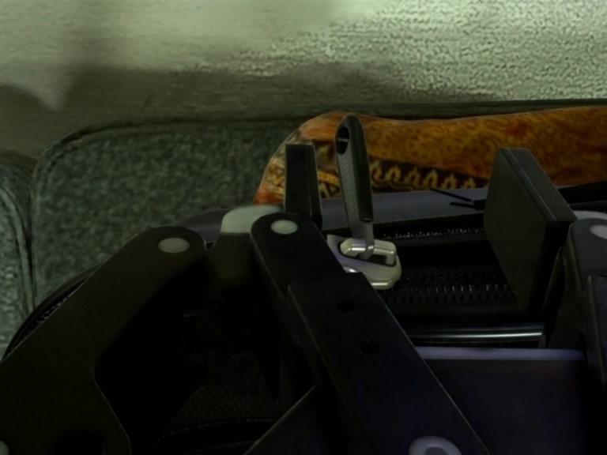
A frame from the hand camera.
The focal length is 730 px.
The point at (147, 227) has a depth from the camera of 52.9cm.
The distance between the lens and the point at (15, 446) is 8.0cm.
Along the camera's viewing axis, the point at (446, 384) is 9.5cm out.
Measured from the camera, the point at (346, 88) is 100.2cm away.
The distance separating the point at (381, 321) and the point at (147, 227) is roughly 45.1cm.
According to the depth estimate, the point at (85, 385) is 8.9cm from the camera.
